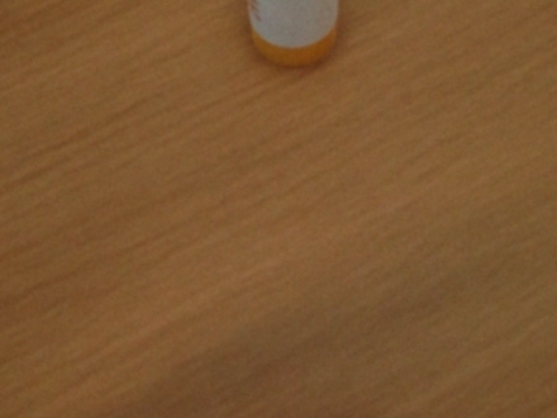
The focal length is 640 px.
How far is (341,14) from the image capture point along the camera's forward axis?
33.4 centimetres

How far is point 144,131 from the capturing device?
310mm

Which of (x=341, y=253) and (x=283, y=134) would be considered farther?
(x=283, y=134)

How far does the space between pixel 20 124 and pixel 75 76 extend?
0.036 m

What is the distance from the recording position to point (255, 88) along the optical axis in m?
0.317

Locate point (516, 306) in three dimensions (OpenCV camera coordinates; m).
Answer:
(0.100, 0.041, 0.265)

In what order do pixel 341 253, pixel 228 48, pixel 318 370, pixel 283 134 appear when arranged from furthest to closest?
pixel 228 48 → pixel 283 134 → pixel 341 253 → pixel 318 370

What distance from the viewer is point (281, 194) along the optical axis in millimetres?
292

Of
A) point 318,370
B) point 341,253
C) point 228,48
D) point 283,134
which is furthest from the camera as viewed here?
point 228,48

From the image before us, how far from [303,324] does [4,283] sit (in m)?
0.131

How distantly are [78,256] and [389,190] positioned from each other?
0.465 ft

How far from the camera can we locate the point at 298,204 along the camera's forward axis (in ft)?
0.951

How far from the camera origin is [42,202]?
0.296 m

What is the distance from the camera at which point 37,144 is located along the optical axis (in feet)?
1.016

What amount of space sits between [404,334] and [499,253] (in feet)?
0.185

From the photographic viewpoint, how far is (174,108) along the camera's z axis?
0.315 metres

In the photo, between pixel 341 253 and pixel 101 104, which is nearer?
pixel 341 253

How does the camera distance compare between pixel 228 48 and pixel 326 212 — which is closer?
pixel 326 212

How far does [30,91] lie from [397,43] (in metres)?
0.184

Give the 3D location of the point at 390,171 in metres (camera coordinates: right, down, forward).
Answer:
(0.052, -0.017, 0.295)

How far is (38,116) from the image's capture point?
0.316m

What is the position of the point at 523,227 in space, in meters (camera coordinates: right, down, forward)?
(0.108, 0.008, 0.280)
